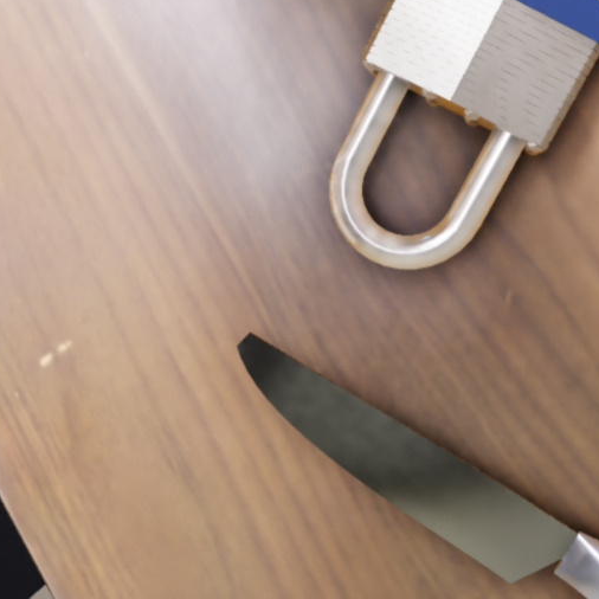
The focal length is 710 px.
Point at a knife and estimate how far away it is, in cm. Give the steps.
Pixel: (478, 525)
Endpoints: (437, 533), (475, 468)
Size in pixels = √((475 − 437)² + (533 − 468)²) = 75 px
Real size ≈ 2.2 cm
Depth = focal length × real size ÷ size in pixels = 710 × 2.2 ÷ 75 = 20.8 cm
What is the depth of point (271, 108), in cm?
20.8
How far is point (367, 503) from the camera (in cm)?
20.9
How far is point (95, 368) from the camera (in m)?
0.223
